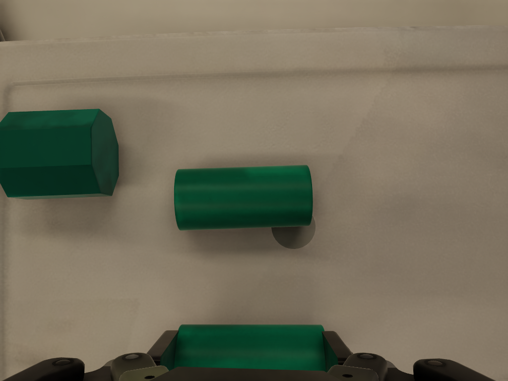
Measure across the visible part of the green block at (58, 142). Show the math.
Real size ≈ 3.8 cm
Edges: (57, 110), (60, 198)
Size in pixels = √((60 − 57)² + (198 − 110)²) = 88 px
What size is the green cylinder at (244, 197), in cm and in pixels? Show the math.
Real size ≈ 5.9 cm
Edges: (174, 200), (312, 195)
Size in pixels = √((312 − 174)² + (200 − 195)²) = 138 px
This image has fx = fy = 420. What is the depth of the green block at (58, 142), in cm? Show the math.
Depth = focal length × real size ÷ size in pixels = 420 × 3.8 ÷ 88 = 18.1 cm
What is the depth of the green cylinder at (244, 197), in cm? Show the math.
Depth = focal length × real size ÷ size in pixels = 420 × 5.9 ÷ 138 = 18.0 cm
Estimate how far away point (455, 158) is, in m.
0.21
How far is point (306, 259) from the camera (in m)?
0.21
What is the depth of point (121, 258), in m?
0.20
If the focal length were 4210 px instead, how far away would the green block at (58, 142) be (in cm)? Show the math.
Depth = focal length × real size ÷ size in pixels = 4210 × 3.8 ÷ 88 = 181.8 cm
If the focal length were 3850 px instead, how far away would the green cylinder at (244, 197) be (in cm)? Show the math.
Depth = focal length × real size ÷ size in pixels = 3850 × 5.9 ÷ 138 = 164.6 cm
